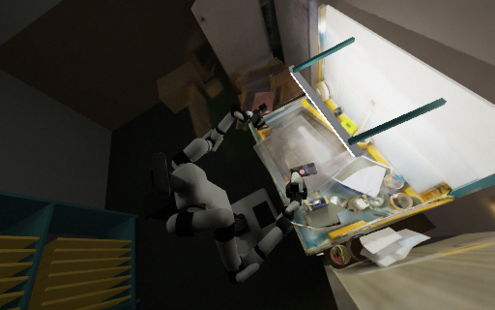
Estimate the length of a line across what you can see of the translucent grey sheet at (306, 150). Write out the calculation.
Actual size ≈ 42.2 cm
Endpoints: (282, 171), (330, 130)
Size in the image = √((330 − 282)² + (171 − 130)²) = 63 px
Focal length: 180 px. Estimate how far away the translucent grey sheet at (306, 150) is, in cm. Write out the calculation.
Depth = focal length × actual size / size in the image = 180 × 42.2 / 63 = 120.6 cm
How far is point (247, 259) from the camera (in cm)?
77.3
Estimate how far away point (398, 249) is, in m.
0.664
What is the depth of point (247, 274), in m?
0.728
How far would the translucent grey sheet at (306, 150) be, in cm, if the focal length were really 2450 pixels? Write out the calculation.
Depth = focal length × actual size / size in the image = 2450 × 42.2 / 63 = 1641.1 cm
